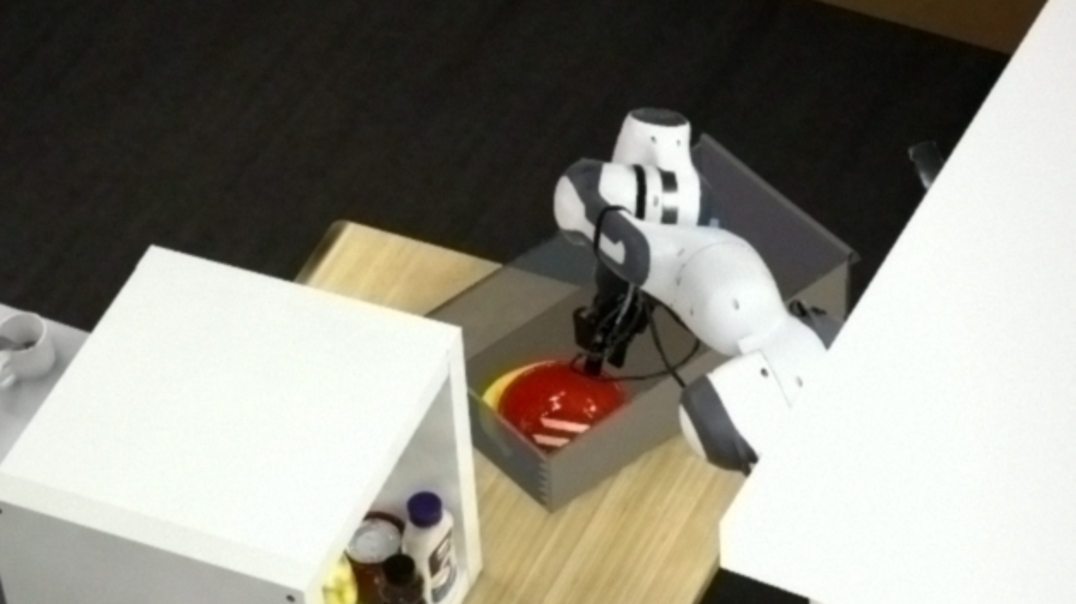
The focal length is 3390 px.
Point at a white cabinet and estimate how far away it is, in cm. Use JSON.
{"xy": [230, 397], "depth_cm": 373.3}
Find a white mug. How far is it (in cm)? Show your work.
Location: (33, 367)
Edge pixels: (6, 318), (27, 381)
Span in the image = sqrt((27 - 6)^2 + (381 - 318)^2) = 66 px
Real span: about 8.6 cm
Depth = focal length * real span / span in the image = 3390 * 8.6 / 66 = 441.7 cm
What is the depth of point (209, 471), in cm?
366.2
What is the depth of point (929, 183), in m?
4.173
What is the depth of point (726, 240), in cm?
374.4
